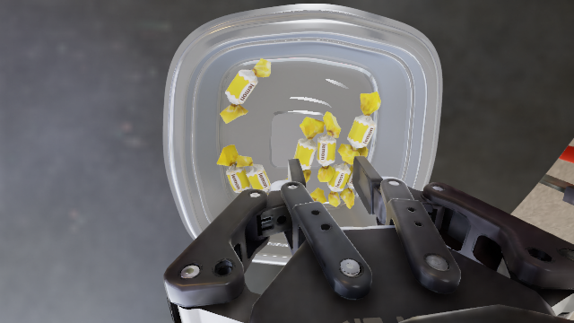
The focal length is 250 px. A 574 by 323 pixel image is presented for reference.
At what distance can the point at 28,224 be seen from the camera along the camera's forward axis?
0.761 ft

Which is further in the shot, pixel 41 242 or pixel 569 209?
pixel 569 209

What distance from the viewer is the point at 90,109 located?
19.6 cm

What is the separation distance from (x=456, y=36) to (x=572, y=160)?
34.6 cm

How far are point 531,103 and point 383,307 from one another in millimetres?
247

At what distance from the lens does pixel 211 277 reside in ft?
0.24

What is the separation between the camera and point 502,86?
20.5cm

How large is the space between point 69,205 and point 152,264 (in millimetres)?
92

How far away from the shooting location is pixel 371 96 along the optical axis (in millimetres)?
192

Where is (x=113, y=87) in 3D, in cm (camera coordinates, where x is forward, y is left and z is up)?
(19.1, 13.1, 5.6)

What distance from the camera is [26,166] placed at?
0.21 metres

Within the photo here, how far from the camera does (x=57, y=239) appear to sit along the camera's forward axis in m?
0.24

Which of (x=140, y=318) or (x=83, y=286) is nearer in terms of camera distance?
(x=83, y=286)

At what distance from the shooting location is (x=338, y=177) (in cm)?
21.3

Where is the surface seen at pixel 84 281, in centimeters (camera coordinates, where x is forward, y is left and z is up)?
(26.1, 20.9, -12.4)

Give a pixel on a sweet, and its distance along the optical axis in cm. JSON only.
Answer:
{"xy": [358, 136], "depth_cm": 19.8}

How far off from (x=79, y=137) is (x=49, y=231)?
0.10 meters

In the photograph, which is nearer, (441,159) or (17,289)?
(441,159)
